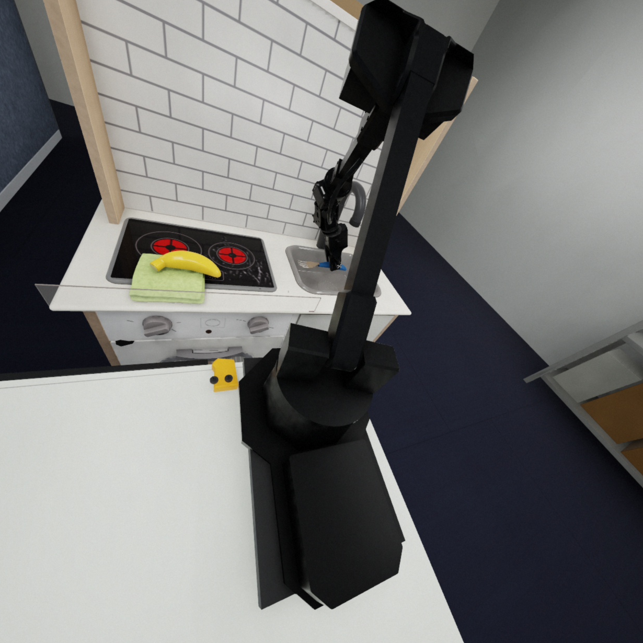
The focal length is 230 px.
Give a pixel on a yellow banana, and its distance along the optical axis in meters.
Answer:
[193,265], 0.414 meters

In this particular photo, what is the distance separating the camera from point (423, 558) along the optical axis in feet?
0.888

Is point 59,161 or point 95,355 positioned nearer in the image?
point 95,355

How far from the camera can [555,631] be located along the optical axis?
72.3cm

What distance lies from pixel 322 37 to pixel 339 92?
0.078m

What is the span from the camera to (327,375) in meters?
0.229

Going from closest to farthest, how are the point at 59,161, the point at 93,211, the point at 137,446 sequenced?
the point at 137,446 < the point at 93,211 < the point at 59,161

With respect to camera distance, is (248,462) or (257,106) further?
(257,106)

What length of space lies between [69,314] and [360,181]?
1.076 m

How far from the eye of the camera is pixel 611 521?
1.082 metres

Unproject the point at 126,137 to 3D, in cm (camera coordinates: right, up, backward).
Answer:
(-35.7, 33.4, -42.3)

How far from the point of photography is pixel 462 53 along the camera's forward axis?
198 millimetres

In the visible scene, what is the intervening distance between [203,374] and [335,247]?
0.398 meters

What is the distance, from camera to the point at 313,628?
205 millimetres

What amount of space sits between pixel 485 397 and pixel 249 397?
152.7 cm

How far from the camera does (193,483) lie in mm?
239

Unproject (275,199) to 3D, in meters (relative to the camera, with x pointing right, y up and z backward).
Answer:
(-0.117, 0.306, -0.589)

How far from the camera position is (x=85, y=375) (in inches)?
10.50

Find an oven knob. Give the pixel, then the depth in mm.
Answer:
(148, 324), 390 mm
